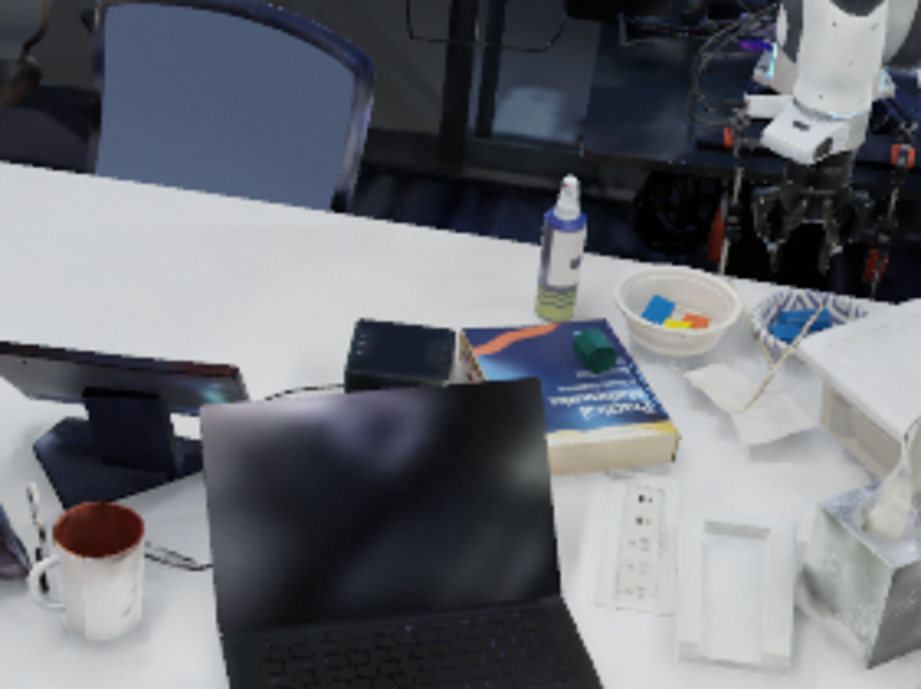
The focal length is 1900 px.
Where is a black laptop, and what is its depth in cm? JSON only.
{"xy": [358, 618], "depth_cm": 183.7}
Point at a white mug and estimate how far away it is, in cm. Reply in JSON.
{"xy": [86, 546], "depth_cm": 183.0}
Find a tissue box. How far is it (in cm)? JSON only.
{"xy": [870, 602], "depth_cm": 181.3}
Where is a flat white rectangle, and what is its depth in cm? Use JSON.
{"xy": [630, 506], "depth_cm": 203.4}
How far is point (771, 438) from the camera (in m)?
2.12
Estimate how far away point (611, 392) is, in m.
2.14
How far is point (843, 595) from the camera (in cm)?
184.6
